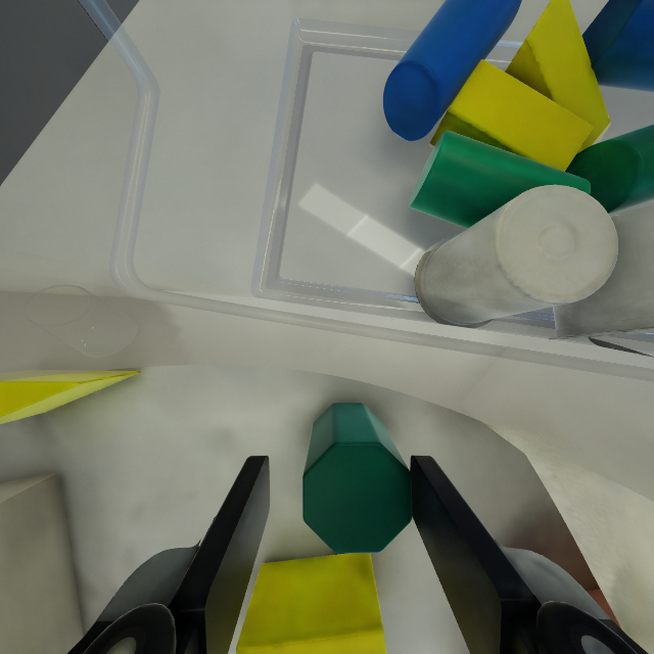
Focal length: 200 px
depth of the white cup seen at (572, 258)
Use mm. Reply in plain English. The photo places the white cup seen at (572, 258) at a depth of 62 millimetres.
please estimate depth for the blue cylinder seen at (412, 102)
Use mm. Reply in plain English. The depth of the blue cylinder seen at (412, 102) is 91 millimetres.
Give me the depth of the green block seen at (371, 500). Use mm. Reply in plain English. The camera is separated from the green block seen at (371, 500) by 70 millimetres.
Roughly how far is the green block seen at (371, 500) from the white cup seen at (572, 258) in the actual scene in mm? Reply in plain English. Between the green block seen at (371, 500) and the white cup seen at (572, 258), the distance is 101 millimetres.
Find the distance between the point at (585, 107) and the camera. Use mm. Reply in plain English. From the viewpoint of this photo, the point at (585, 107) is 98 millimetres away.
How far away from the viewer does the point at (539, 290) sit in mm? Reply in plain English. The depth of the point at (539, 290) is 61 millimetres.
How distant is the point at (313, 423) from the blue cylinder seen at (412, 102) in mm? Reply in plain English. The blue cylinder seen at (412, 102) and the point at (313, 423) are 162 millimetres apart.
